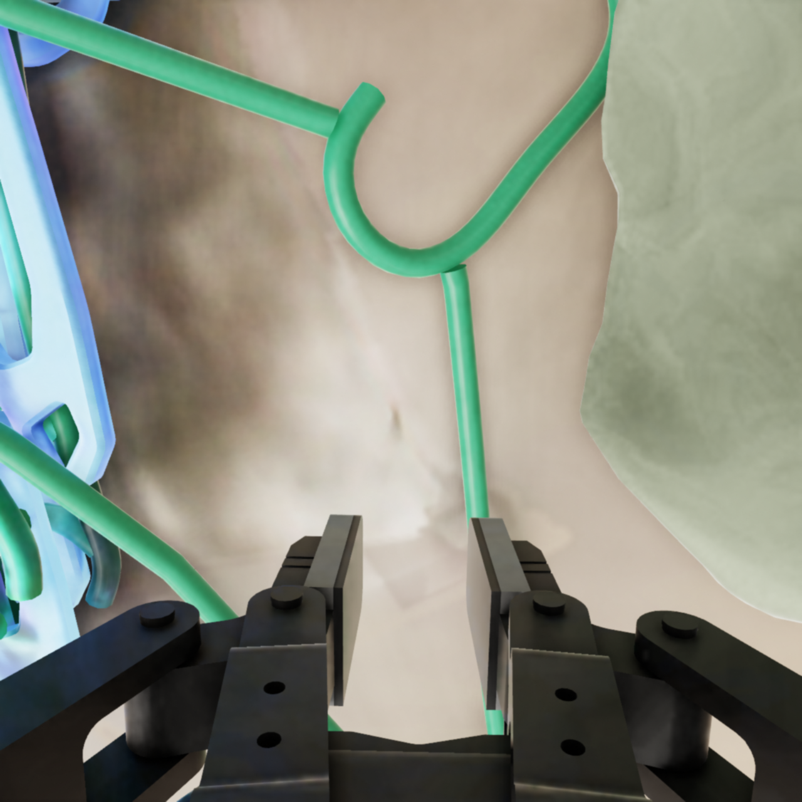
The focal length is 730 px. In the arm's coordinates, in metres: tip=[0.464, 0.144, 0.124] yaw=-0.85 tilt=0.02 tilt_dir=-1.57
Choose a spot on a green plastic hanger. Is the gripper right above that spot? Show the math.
Green plastic hanger: pixel (347, 217)
Spot straight below the gripper: (410, 460)
Error right in the picture ≈ -0.017 m
Error up in the picture ≈ 0.073 m
Picture right, in the arm's axes = (cos(yaw), sin(yaw)) = (cos(-0.85), sin(-0.85)) = (0.660, -0.751)
Picture up, in the arm's axes = (-sin(yaw), cos(yaw)) = (0.751, 0.660)
Move = error right · picture right + error up · picture up = -0.017 · (0.660, -0.751) + 0.073 · (0.751, 0.660) = (0.044, 0.061) m
New position = tip + move = (0.464, 0.144) + (0.044, 0.061) = (0.508, 0.205) m
Length of the move = √(0.044² + 0.061²) = 0.075 m
Lined up (within 0.02 m)? 0.075 ≥ 0.02, so no
